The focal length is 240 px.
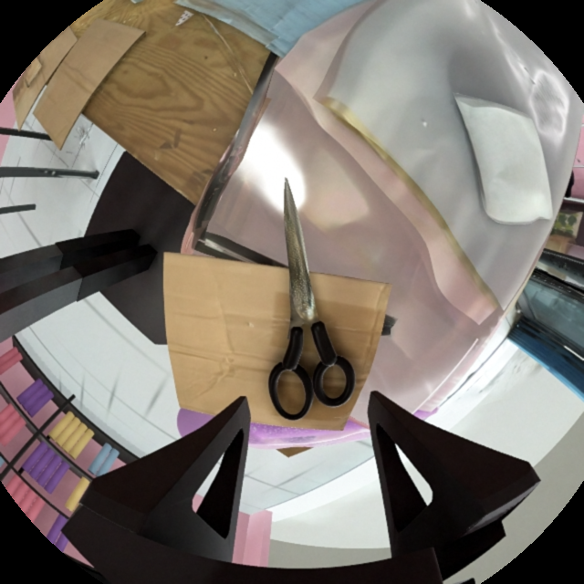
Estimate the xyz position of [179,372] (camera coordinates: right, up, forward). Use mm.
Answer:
(-103, -74, 194)

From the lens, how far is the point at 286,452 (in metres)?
0.575

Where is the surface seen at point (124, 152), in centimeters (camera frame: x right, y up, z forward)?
(-61.4, 51.1, 62.2)

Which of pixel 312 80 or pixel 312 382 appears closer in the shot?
pixel 312 80

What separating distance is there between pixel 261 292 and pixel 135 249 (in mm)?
686

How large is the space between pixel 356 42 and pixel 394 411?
0.193 metres

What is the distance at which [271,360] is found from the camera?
185 millimetres

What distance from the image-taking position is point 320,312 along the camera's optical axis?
0.171 meters

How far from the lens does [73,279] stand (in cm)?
37.4

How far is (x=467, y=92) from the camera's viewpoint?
0.327ft

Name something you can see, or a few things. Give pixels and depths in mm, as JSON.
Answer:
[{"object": "black handled scissors", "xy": [297, 251], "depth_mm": 155}]

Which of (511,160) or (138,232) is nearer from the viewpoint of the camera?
(511,160)

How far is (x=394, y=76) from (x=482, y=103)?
0.255 feet

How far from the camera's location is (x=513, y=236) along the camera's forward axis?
14.0 centimetres

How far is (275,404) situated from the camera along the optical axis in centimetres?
18.6

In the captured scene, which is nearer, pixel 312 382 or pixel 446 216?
pixel 446 216

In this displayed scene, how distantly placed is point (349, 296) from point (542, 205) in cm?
20.9

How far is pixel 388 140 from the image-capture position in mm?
127
